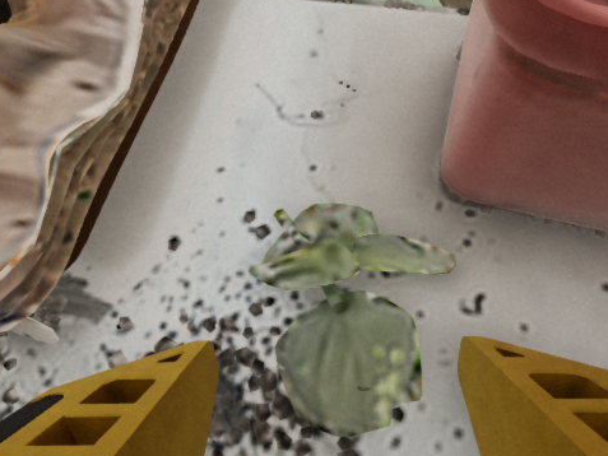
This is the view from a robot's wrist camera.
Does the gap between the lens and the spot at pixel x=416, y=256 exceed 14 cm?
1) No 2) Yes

1

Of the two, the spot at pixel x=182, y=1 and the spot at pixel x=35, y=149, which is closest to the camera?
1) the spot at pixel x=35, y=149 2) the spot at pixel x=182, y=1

1

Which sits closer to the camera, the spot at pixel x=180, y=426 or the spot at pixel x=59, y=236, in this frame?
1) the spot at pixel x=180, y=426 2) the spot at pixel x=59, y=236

1

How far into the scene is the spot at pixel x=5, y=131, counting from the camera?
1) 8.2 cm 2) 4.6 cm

1

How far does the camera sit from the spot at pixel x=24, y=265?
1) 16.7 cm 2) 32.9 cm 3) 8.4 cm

3

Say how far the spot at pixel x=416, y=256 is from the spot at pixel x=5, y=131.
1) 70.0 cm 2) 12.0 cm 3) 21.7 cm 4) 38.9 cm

2

